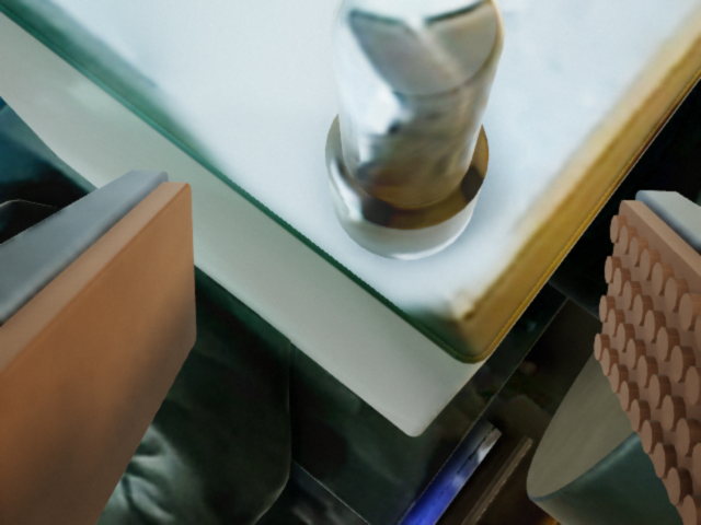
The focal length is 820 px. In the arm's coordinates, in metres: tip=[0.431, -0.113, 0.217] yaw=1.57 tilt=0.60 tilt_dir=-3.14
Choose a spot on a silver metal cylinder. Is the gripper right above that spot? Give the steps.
Silver metal cylinder: at (394, 104)
Spot straight below the gripper: (379, 428)
Error right in the image ~ -0.001 m
Error up in the image ~ 0.020 m
Image right, in the arm's axes = (cos(yaw), sin(yaw)) = (cos(1.57), sin(1.57)) = (0.001, 1.000)
Image up, in the arm's axes = (-sin(yaw), cos(yaw)) = (-1.000, 0.001)
Move = error right * image right + error up * image up = -0.001 * (0.001, 1.000) + 0.020 * (-1.000, 0.001) = (-0.020, -0.001) m
Goal = tip + move = (0.431, -0.113) + (-0.020, -0.001) = (0.411, -0.114) m
Length of the move = sqrt((-0.020)**2 + (-0.001)**2) = 0.02002 m
Lined up (within 0.02 m)? 0.02002 >= 0.02, so no
